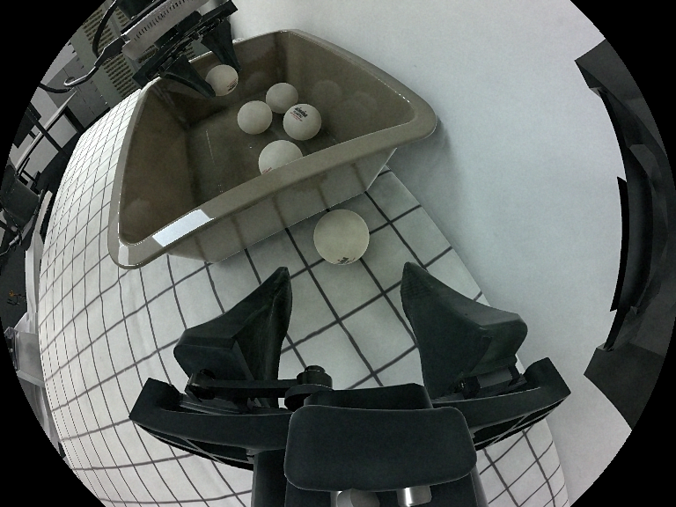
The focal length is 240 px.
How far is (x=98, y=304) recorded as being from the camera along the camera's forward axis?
0.553ft

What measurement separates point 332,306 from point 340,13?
0.878ft

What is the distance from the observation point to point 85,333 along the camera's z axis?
15.3 centimetres

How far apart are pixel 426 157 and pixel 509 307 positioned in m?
0.139

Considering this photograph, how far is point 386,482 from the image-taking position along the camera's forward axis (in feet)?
0.058

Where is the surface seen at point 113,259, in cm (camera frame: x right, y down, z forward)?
(-12.6, 0.3, 9.1)

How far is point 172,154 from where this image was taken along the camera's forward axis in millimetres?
202

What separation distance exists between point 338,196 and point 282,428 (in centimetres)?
17.1

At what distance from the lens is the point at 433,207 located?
0.196 meters

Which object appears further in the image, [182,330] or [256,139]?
[256,139]

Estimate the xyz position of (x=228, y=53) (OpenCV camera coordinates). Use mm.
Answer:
(-124, -226, 179)

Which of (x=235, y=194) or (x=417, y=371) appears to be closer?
(x=235, y=194)

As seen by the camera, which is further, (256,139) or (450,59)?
(256,139)

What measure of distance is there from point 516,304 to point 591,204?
0.332ft

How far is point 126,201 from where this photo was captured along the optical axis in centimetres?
11.1

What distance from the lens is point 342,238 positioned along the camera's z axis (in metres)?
0.152

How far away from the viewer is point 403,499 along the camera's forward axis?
0.65 inches
